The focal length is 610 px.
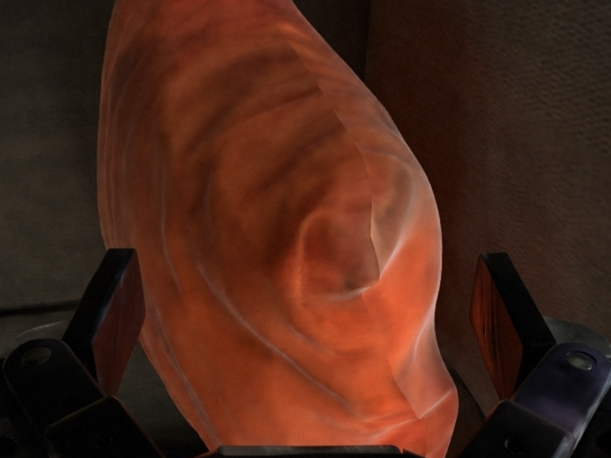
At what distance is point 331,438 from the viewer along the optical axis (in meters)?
0.284

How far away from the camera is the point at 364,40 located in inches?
19.82

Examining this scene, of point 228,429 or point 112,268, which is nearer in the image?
point 112,268

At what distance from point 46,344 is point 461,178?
0.269 meters

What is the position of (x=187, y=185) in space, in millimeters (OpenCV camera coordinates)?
(-47, -18, 246)

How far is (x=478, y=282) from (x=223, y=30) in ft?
0.586

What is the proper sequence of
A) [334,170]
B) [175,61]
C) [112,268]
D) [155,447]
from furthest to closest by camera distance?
1. [175,61]
2. [334,170]
3. [112,268]
4. [155,447]

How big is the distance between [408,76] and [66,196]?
36.2cm

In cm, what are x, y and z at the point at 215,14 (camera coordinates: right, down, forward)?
(-4.1, -9.8, 28.0)

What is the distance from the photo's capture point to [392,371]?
9.14 inches

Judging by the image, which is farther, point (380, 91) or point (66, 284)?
point (66, 284)

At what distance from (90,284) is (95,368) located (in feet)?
0.069

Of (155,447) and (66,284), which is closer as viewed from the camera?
(155,447)

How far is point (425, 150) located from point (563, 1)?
158mm

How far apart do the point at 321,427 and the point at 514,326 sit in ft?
0.552

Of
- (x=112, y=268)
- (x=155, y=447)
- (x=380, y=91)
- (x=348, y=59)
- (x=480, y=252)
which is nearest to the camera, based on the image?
(x=155, y=447)

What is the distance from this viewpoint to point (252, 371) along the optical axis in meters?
0.260

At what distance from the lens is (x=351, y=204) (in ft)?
0.612

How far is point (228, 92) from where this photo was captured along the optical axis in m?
0.255

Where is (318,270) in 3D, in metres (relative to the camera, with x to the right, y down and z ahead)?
(0.004, 0.013, 0.188)

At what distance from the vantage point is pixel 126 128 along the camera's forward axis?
310mm

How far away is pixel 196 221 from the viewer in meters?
0.239

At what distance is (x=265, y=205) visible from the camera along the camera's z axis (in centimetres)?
20.5
